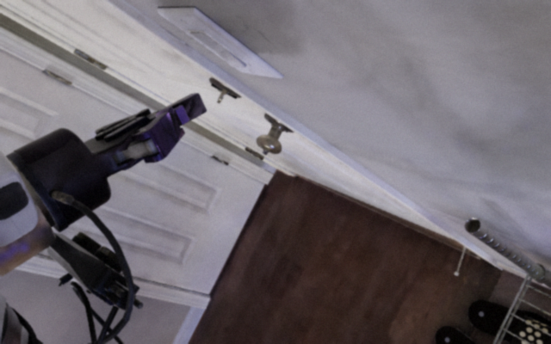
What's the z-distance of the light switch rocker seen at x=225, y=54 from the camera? 0.477 meters
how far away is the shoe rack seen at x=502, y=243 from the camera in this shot 0.643 meters
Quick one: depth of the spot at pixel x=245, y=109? 0.932 meters
